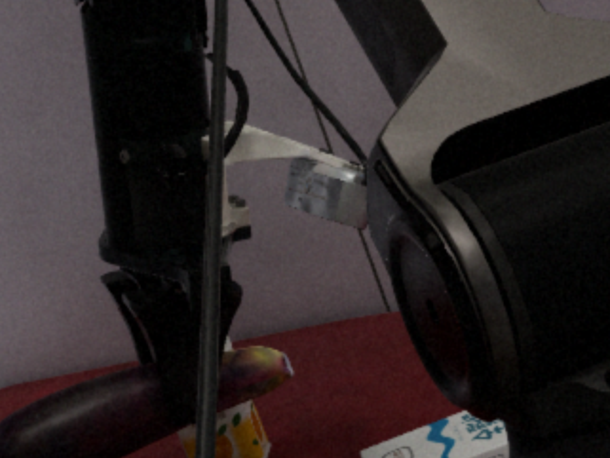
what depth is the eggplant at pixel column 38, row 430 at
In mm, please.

approx. 947 mm

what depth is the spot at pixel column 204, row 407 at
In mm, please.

approx. 360 mm

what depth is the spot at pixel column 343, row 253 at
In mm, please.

approx. 1379 mm

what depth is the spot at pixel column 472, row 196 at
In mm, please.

approx. 480 mm

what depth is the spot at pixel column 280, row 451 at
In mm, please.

approx. 1129 mm

